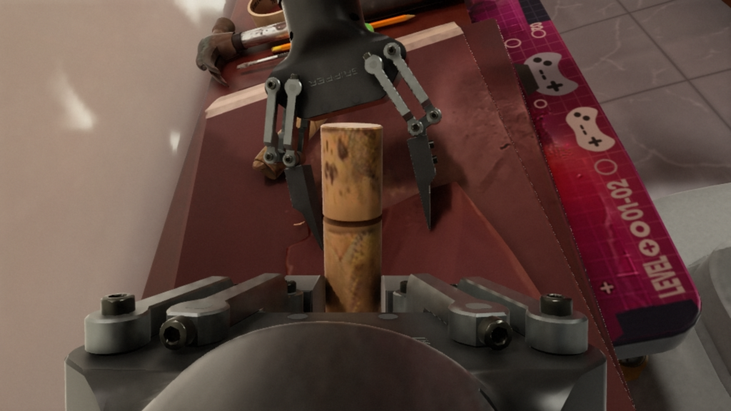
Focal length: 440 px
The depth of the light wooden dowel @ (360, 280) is 6.7 in.
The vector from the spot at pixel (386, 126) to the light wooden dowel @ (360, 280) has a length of 8.5 in.
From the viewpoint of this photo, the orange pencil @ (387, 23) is 18.3 in away.
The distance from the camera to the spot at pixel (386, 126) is 14.4 in.
